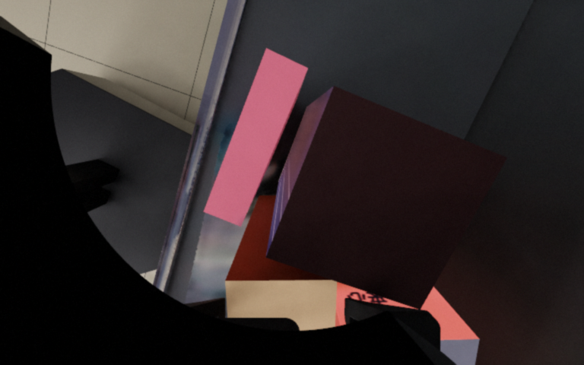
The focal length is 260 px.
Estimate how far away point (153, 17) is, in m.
1.03
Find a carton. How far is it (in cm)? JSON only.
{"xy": [364, 201], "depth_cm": 14.2}
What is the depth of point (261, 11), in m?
0.30
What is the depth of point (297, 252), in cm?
14.9
